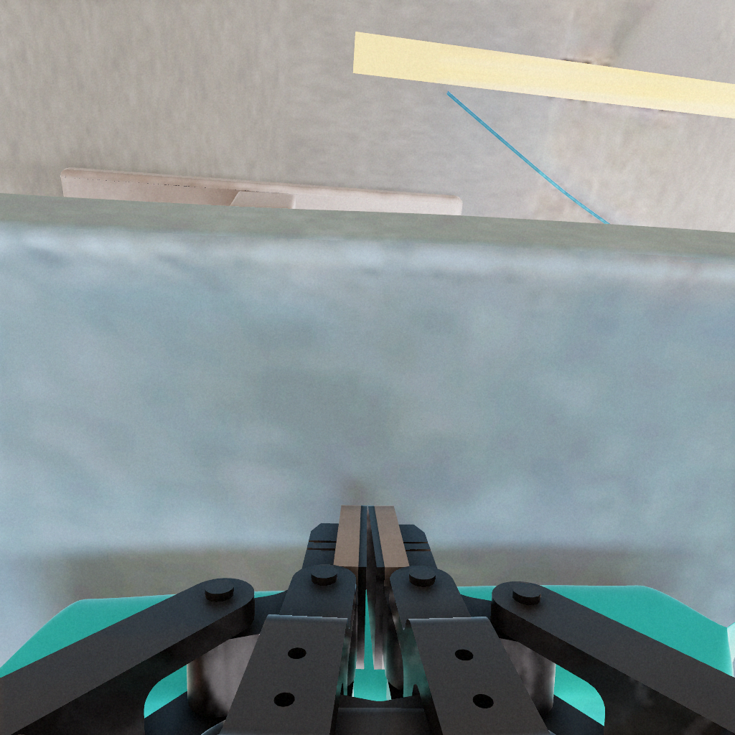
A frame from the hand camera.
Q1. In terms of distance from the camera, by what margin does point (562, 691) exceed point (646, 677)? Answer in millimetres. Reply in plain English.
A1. 57mm, approximately.

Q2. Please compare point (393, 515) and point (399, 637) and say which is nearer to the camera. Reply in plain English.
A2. Closer: point (399, 637)

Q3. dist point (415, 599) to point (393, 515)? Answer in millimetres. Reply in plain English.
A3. About 41mm, straight-line.

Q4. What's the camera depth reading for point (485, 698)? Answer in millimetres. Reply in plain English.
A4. Somewhere near 72mm.

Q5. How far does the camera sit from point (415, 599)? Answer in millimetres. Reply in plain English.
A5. About 103mm from the camera.

